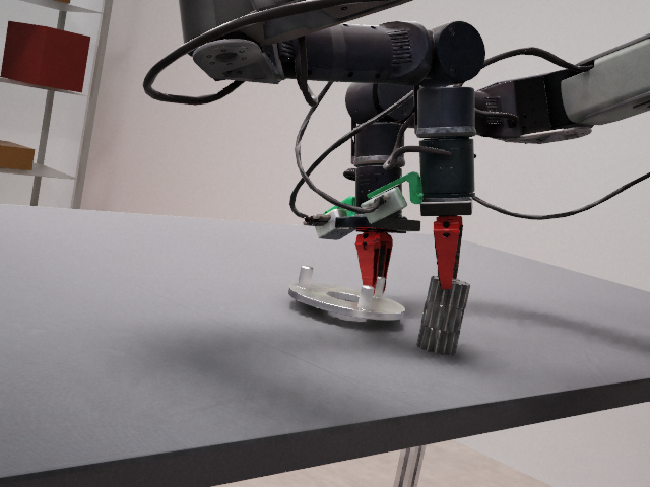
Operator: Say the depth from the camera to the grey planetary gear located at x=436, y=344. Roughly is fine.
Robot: 0.98 m.
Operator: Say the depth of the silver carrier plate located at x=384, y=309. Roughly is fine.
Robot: 1.06 m.
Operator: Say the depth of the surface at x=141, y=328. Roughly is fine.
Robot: 0.86 m.
